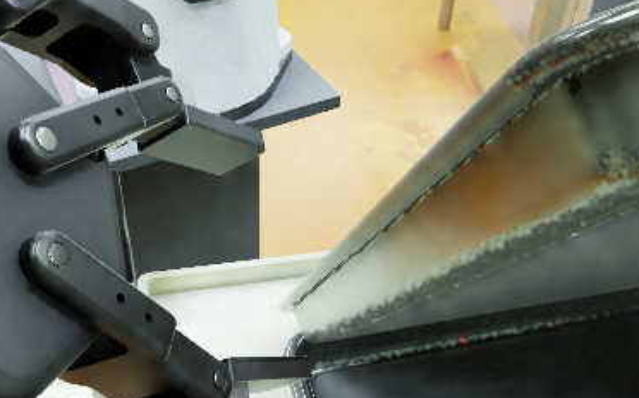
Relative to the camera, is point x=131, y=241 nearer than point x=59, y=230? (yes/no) no
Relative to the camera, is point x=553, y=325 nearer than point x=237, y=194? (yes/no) yes
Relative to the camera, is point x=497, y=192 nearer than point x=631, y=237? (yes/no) yes
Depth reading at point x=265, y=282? The camera is separated from point x=265, y=282 by 55.3 centimetres.
